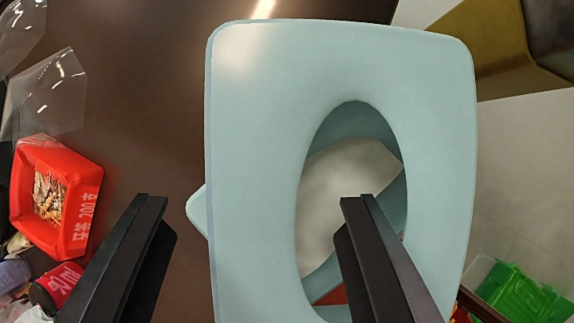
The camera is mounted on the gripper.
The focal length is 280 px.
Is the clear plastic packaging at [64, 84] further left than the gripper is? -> Yes
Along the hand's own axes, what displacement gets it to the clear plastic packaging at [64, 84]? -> Shift 20.3 cm left, 2.7 cm up and 15.6 cm forward.
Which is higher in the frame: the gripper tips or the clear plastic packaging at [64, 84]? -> In the frame, the clear plastic packaging at [64, 84] appears higher than the gripper tips.
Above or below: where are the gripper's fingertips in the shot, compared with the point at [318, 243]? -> The gripper's fingertips appear above the point at [318, 243] in the shot.
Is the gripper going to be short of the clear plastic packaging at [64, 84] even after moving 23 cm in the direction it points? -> No
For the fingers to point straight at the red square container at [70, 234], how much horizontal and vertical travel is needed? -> Roughly 19.0 cm left and 10.3 cm down.
